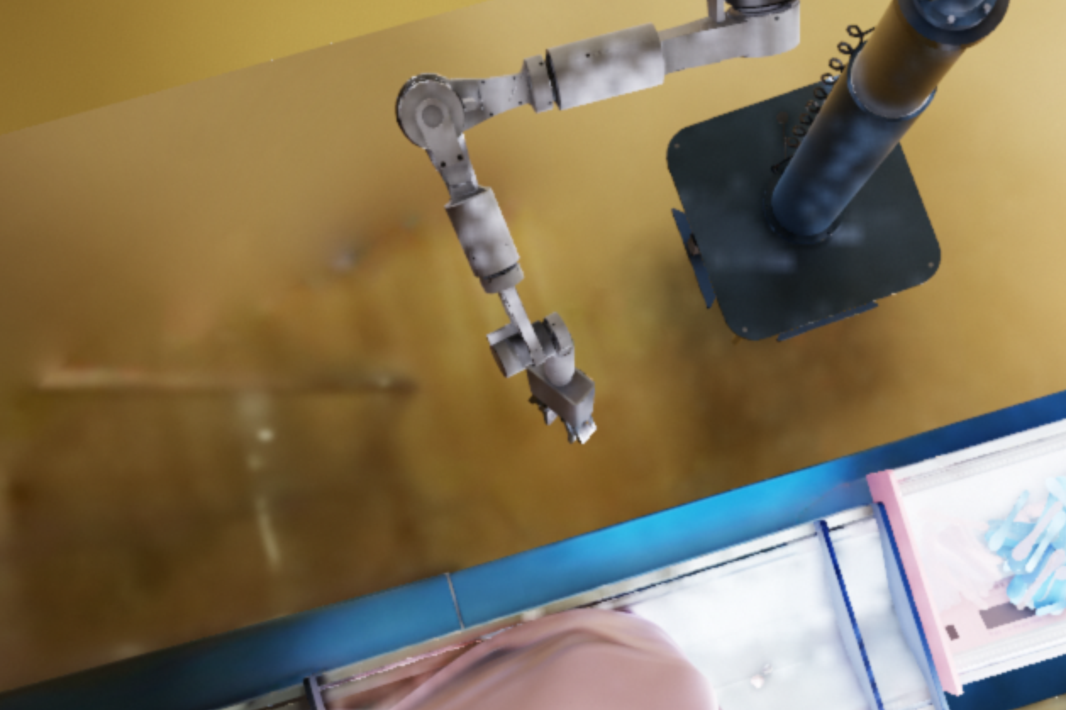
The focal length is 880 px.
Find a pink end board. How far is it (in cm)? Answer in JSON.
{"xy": [897, 510], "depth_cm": 146.7}
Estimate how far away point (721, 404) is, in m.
2.25
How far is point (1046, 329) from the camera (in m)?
2.28
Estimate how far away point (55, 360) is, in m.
2.24
